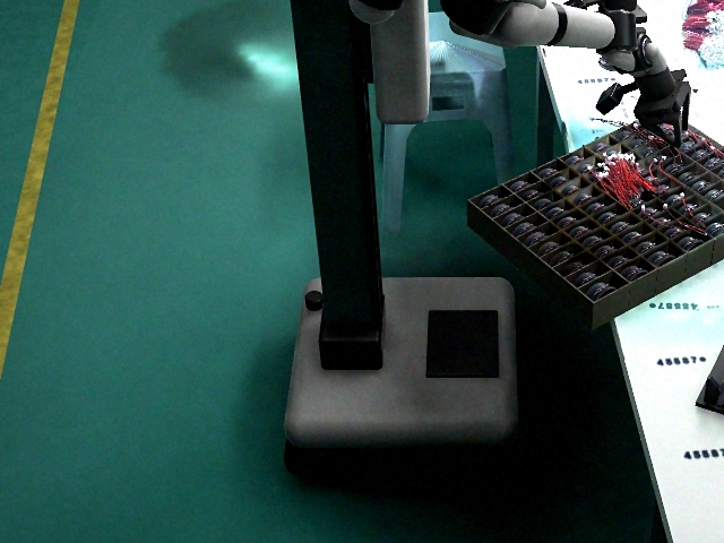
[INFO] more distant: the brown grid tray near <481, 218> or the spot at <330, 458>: The spot at <330, 458>
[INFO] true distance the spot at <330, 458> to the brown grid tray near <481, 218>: 0.7m
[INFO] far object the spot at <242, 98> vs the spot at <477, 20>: The spot at <242, 98>
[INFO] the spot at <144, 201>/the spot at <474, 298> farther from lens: The spot at <144, 201>
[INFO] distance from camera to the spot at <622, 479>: 2.9m
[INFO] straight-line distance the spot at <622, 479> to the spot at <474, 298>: 0.5m
